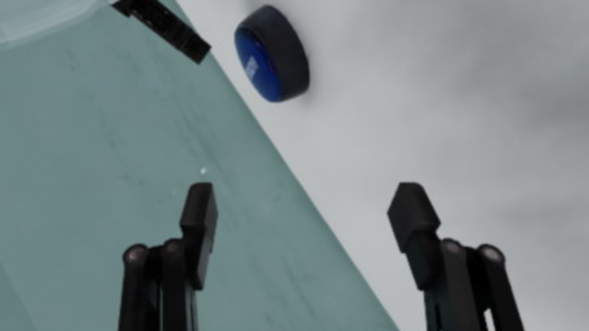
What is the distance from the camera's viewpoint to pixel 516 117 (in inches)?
5.37

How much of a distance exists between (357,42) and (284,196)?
33.9 centimetres

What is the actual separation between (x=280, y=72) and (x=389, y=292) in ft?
1.116

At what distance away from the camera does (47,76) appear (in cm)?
46.9

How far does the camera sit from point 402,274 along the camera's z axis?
1.134 ft

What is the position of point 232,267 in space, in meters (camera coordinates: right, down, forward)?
(-0.099, 0.162, 0.464)

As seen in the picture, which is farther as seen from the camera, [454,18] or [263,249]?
[263,249]

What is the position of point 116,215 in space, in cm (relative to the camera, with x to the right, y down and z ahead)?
(-28.0, 7.9, 44.8)

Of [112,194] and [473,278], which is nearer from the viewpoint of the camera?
[473,278]

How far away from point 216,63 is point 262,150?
0.592ft

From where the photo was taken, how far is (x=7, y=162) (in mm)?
434

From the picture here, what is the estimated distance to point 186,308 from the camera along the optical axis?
73 millimetres

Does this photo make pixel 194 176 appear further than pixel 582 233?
Yes

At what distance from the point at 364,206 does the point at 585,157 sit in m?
0.215

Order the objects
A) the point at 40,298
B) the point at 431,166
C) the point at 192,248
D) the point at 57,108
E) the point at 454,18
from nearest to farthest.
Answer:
the point at 192,248 → the point at 454,18 → the point at 431,166 → the point at 40,298 → the point at 57,108

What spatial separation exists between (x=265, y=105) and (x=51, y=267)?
1.307 ft

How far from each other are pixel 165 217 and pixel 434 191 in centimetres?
39.6

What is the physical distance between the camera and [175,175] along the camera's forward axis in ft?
1.561

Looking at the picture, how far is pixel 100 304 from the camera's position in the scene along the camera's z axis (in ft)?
1.379

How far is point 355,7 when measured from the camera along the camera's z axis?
0.585ft

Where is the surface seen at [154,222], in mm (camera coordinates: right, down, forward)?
(-222, 91, 456)

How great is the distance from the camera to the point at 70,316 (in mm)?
410

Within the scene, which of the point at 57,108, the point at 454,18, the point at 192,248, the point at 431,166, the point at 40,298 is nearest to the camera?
the point at 192,248
